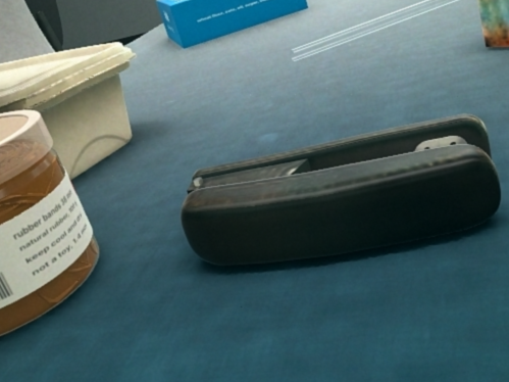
Give me a length estimate for the black stapler. Measure in cm. A rough figure will do. Leave out the unit. 11
Work out whether the black stapler or the clear straw is the more distant one. clear straw
Depth estimate for the blue cookie box @ x=242, y=5, please. Measure in cm. A rough figure will do. Leave out the unit. 74
